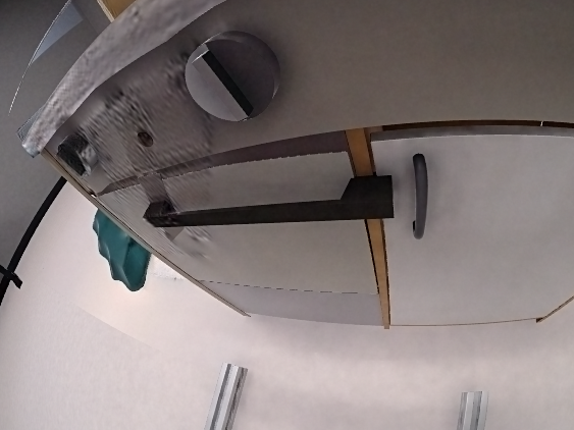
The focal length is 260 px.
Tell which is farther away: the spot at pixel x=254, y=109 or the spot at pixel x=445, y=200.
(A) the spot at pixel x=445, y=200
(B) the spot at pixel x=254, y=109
(A)

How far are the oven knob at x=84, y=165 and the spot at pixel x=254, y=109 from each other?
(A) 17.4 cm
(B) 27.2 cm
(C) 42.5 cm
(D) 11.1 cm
(A)

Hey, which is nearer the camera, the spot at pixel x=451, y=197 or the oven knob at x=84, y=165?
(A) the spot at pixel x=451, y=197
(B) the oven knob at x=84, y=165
(A)

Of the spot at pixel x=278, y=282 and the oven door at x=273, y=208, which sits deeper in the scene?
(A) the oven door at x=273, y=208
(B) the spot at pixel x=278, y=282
(B)

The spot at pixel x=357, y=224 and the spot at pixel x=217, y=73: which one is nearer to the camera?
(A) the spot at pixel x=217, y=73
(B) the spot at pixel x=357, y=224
(A)

